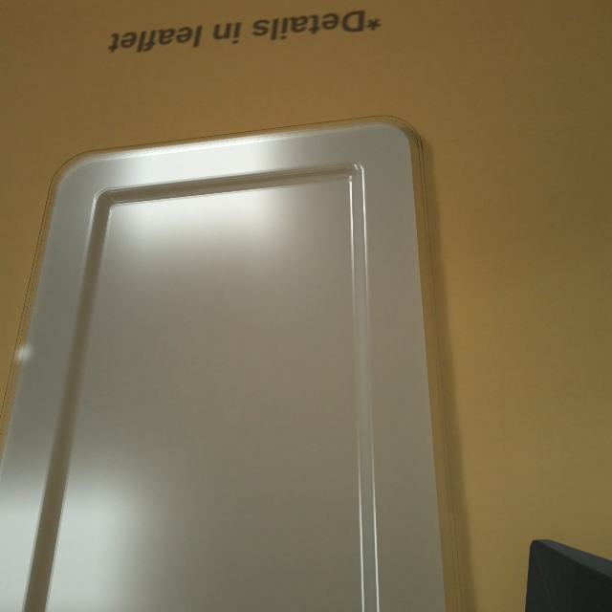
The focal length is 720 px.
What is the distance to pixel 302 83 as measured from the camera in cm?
24.2

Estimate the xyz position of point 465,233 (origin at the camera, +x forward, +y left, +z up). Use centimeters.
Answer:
(20.4, -4.5, 2.0)

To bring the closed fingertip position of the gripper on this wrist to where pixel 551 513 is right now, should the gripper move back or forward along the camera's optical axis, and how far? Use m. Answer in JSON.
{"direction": "forward", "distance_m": 0.060}

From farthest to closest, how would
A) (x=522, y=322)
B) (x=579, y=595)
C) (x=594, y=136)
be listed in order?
1. (x=594, y=136)
2. (x=522, y=322)
3. (x=579, y=595)

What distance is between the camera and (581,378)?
17.9 cm

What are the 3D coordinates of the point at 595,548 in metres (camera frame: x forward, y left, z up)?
(0.160, -0.064, -0.054)

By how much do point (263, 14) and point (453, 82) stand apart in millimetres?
78

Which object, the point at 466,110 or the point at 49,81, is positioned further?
the point at 49,81

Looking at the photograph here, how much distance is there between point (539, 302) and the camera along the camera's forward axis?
190mm

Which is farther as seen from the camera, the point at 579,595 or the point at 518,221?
the point at 518,221

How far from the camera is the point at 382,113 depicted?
230mm

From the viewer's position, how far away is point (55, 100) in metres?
0.260

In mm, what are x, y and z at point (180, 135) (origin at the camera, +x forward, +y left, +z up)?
(242, 42, 57)

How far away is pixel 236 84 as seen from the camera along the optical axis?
248mm

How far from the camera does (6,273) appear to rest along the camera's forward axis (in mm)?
228

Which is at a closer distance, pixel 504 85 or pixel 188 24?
pixel 504 85

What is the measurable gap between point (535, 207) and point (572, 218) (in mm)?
10

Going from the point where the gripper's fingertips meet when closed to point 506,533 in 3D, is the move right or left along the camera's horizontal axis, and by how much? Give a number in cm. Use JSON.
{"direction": "right", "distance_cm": 5.6}

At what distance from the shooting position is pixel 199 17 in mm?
267

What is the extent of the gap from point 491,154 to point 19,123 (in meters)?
0.164

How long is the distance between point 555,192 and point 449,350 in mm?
57

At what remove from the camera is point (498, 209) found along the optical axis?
206mm

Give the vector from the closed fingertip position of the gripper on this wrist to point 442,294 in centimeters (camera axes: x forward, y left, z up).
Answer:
(9.1, -4.8, 4.3)

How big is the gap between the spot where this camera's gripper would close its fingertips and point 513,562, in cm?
8.2

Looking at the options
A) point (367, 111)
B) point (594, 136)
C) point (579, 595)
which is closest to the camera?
point (579, 595)

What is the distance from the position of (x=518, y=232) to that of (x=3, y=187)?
0.553 feet

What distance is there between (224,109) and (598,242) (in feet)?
0.415
